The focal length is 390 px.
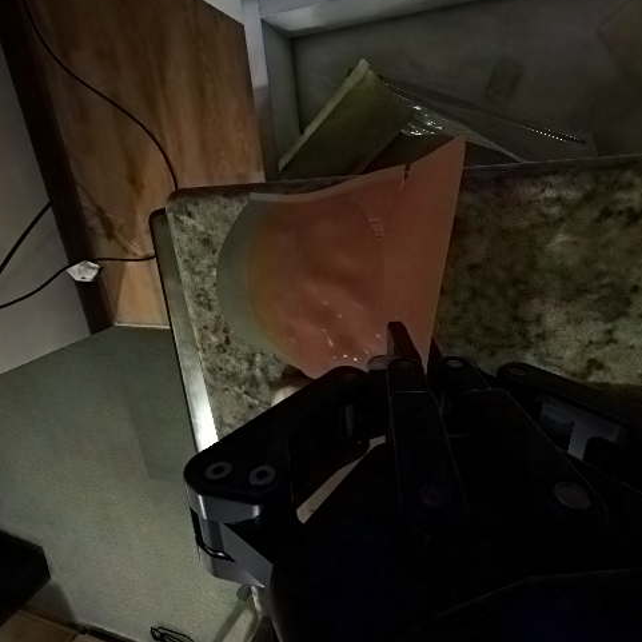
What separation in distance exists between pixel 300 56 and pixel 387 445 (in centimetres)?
40.1

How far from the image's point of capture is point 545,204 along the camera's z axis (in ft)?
0.760

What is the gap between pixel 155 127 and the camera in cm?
127.9

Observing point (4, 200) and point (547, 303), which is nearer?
point (547, 303)

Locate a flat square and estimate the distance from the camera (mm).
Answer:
(637, 40), 275 mm

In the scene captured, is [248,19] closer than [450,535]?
No

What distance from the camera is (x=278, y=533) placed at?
8.0 centimetres

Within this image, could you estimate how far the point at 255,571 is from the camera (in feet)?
0.264

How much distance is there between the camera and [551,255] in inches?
9.46

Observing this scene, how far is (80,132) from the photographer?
4.570 feet

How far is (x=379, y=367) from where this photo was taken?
134 millimetres

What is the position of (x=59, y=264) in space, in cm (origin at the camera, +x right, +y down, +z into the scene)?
(-91.3, -20.2, 146.1)

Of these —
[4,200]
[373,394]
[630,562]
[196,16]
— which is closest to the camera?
[630,562]

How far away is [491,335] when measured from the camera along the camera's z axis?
273mm

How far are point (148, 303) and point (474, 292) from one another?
59.17 inches

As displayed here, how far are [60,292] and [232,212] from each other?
1432 mm

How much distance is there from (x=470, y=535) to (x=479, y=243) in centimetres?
22.1

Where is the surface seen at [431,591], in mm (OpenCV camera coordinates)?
(18, 42, 61)
